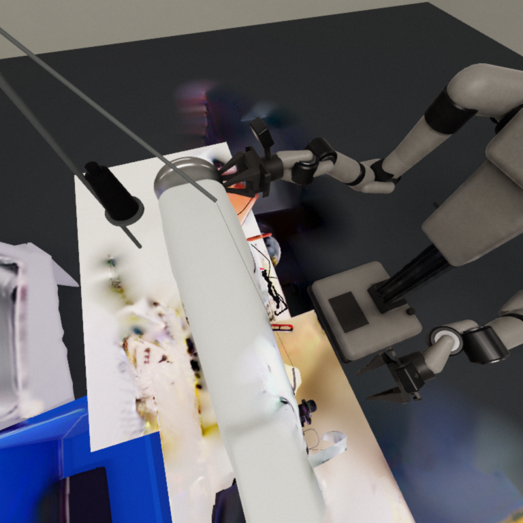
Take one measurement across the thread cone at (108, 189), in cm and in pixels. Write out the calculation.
Physical size ≈ 5.9 cm
Edges: (98, 199), (119, 181)
Apparent size = √((119 - 98)² + (199 - 181)²) = 28 px
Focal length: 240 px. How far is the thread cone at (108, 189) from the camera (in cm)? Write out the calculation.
Depth = focal length × physical size / apparent size = 240 × 5.9 / 28 = 50.6 cm
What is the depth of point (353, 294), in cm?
139.0
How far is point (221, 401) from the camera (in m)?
0.28
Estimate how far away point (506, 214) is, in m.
0.55
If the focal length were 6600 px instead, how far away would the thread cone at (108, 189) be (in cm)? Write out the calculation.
Depth = focal length × physical size / apparent size = 6600 × 5.9 / 28 = 1390.7 cm
